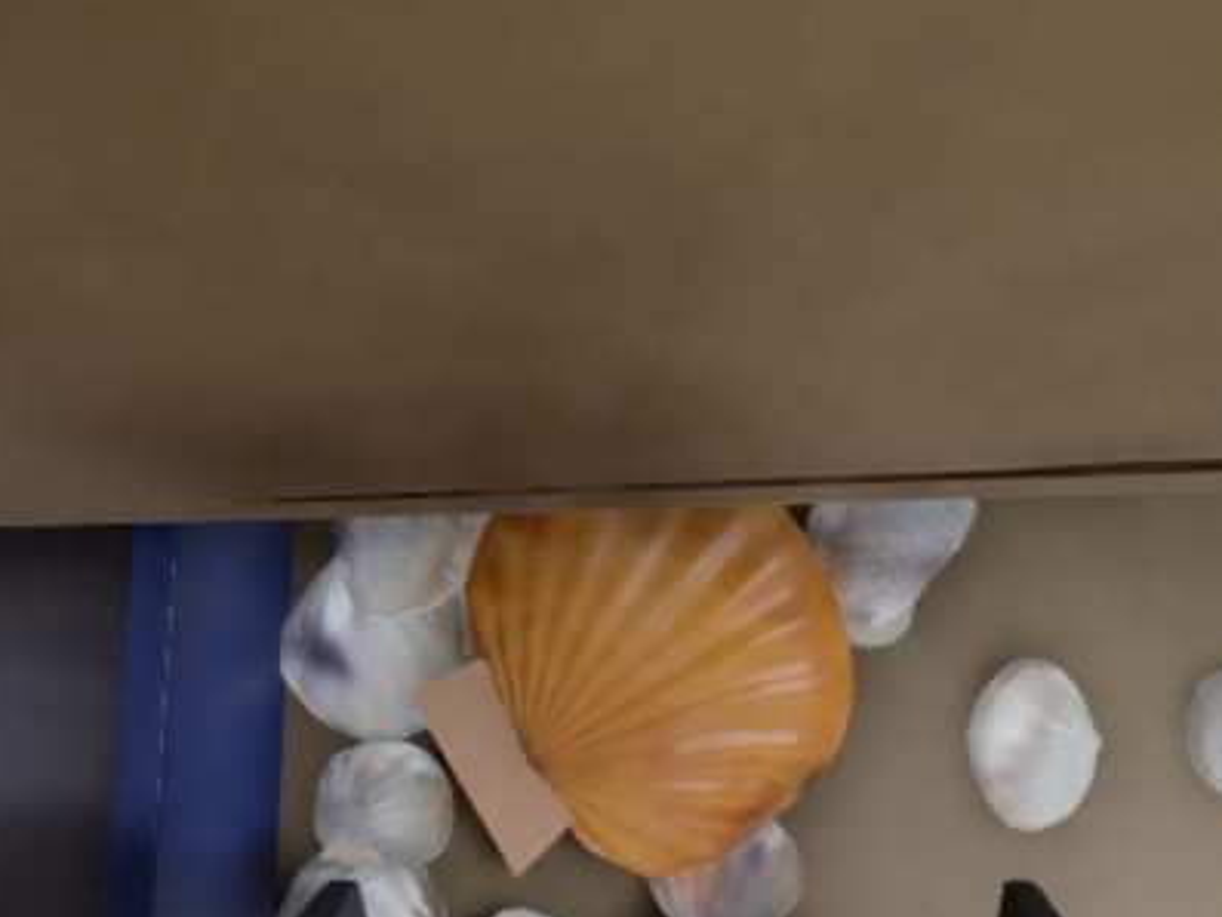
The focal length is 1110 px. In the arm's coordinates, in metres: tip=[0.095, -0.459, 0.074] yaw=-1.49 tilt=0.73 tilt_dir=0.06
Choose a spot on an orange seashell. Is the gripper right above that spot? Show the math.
Orange seashell: pixel (614, 696)
Spot straight below the gripper: (687, 825)
Offset right in the picture ≈ -0.011 m
Offset up in the picture ≈ 0.018 m
Picture right, in the arm's axes = (cos(yaw), sin(yaw)) = (cos(-1.49), sin(-1.49)) = (0.081, -0.997)
Picture up, in the arm's axes = (-sin(yaw), cos(yaw)) = (0.997, 0.081)
Move = offset right × picture right + offset up × picture up = -0.011 × (0.081, -0.997) + 0.018 × (0.997, 0.081) = (0.017, 0.012) m
New position = tip + move = (0.095, -0.459) + (0.017, 0.012) = (0.112, -0.447) m
Distance to move = √(0.017² + 0.012²) = 0.021 m
Lined up (within 0.02 m)? 0.021 ≥ 0.02, so no
